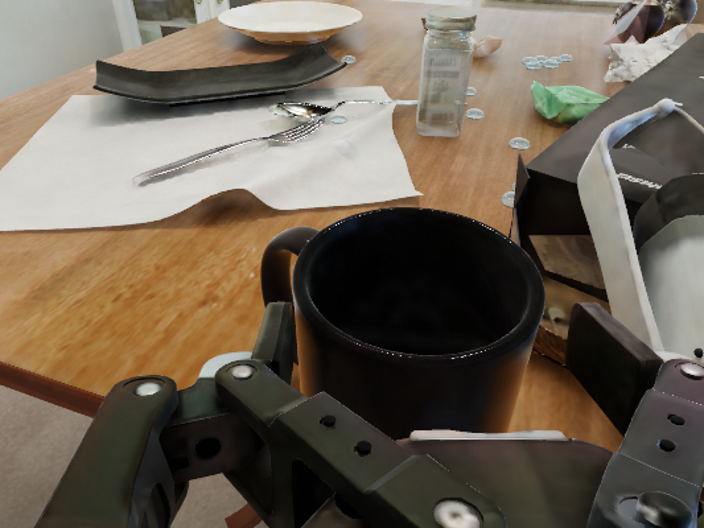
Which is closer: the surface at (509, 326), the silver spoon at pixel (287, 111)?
surface at (509, 326)
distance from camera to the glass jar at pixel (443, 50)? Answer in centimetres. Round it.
44
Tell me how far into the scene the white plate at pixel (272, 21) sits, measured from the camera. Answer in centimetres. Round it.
84
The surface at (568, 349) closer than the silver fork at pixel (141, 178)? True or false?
True.
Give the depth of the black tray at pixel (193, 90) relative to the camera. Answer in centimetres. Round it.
56
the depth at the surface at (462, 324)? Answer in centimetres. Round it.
22
